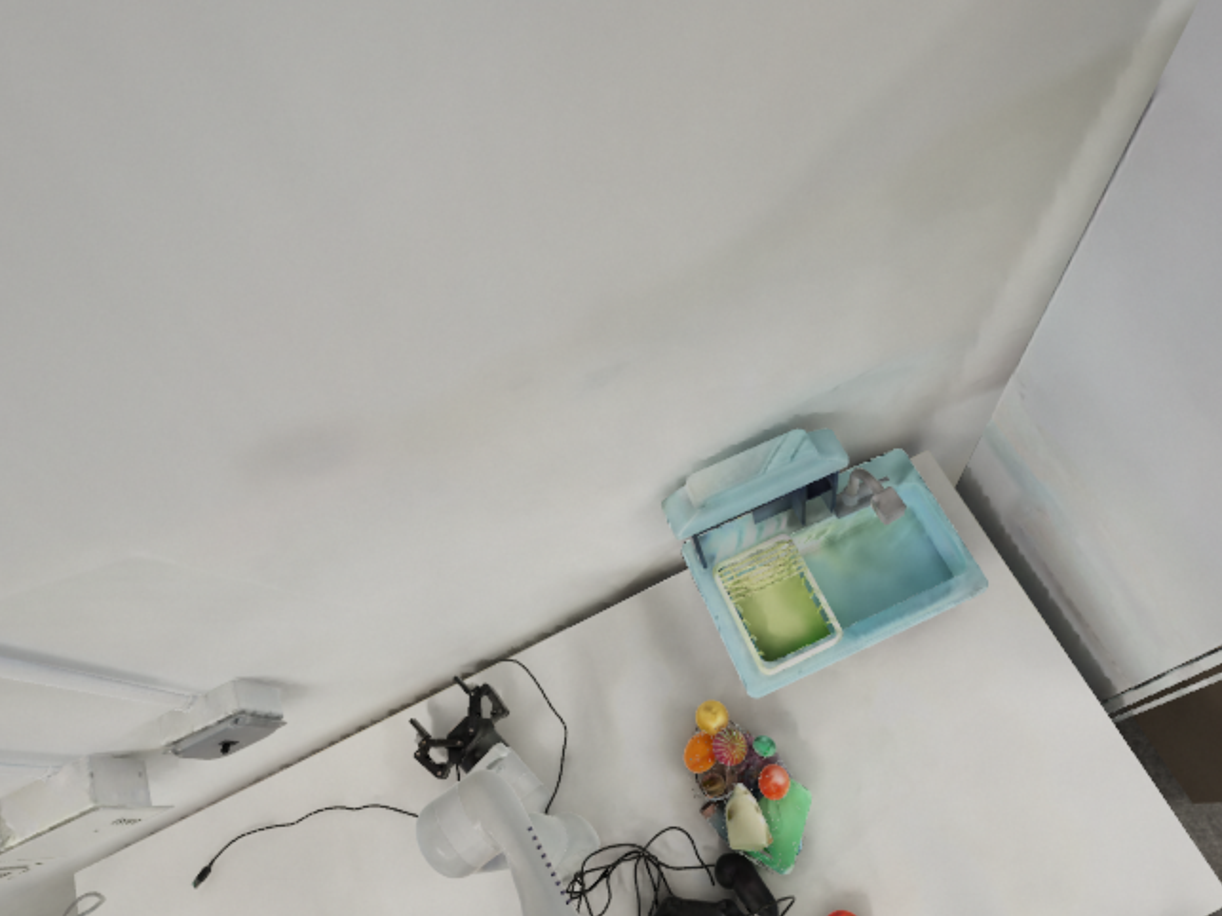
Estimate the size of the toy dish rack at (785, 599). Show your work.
Physical span ~ 18.5 cm
Edge pixels: (750, 549), (805, 659)
Apparent span = sqrt((805 - 750)**2 + (659 - 549)**2) = 123 px
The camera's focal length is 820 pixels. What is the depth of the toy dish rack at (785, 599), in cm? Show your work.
Depth = focal length * physical span / apparent span = 820 * 18.5 / 123 = 123.3 cm
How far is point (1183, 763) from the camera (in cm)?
175.4
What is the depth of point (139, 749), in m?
1.056
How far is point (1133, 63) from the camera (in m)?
0.806
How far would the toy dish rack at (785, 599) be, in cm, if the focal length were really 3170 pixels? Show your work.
Depth = focal length * physical span / apparent span = 3170 * 18.5 / 123 = 476.8 cm
